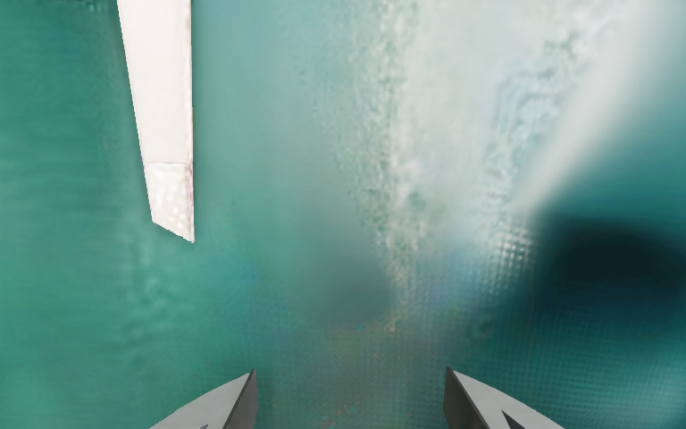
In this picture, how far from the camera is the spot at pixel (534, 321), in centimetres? 16.7
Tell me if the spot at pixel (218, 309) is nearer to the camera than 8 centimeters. no
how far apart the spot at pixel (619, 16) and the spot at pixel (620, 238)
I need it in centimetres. 5.9
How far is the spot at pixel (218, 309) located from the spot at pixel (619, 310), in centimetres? 11.7
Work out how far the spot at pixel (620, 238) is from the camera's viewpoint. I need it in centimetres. 15.7
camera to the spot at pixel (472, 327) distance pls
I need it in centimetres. 16.7
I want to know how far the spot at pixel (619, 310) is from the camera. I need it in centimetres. 16.6
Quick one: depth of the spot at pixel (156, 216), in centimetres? 14.5
